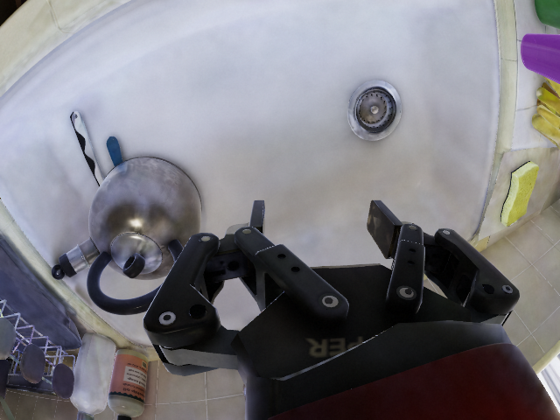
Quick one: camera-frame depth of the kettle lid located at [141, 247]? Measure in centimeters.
About 31.4 centimetres.
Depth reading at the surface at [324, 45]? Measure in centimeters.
About 35.4 centimetres.
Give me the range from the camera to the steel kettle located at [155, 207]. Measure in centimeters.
About 32.1 centimetres.
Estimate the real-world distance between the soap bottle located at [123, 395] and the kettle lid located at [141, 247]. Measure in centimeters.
About 27.4 centimetres.
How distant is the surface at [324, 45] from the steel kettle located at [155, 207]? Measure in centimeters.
About 34.7 centimetres.
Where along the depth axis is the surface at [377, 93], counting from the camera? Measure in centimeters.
About 42.6 centimetres.
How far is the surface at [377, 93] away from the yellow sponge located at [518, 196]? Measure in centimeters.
About 32.2 centimetres.
